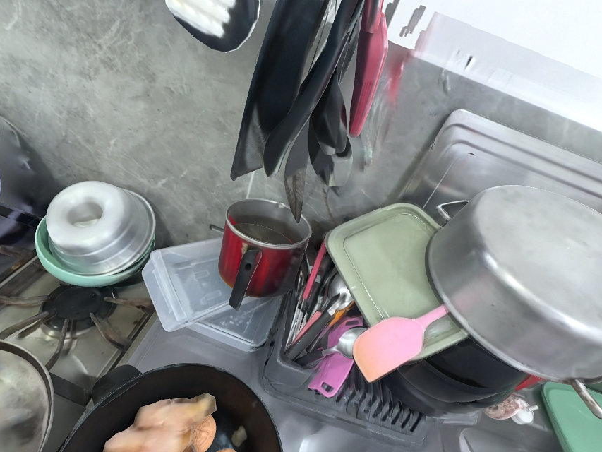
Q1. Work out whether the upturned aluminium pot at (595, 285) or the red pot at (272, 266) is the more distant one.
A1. the red pot

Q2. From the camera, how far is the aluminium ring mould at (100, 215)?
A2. approx. 21 inches

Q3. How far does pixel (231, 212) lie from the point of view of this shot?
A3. approx. 18 inches

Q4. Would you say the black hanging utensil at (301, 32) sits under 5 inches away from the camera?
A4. no

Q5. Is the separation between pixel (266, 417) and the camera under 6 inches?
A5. no

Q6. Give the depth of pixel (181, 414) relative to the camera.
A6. approx. 14 inches

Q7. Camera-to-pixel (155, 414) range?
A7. approx. 14 inches

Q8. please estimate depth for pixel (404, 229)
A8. approx. 17 inches

